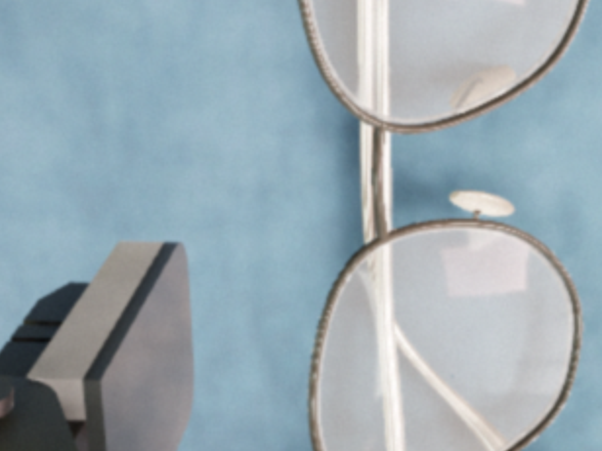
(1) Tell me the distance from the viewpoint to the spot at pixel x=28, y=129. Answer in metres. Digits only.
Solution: 0.25
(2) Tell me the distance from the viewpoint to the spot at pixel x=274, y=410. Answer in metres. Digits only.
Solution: 0.26
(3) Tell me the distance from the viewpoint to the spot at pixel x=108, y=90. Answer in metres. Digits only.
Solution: 0.24
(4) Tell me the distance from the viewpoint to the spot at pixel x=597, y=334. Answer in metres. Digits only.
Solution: 0.25
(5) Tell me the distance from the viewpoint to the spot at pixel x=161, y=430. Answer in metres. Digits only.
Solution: 0.15
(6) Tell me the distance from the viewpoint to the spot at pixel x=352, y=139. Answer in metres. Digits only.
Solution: 0.24
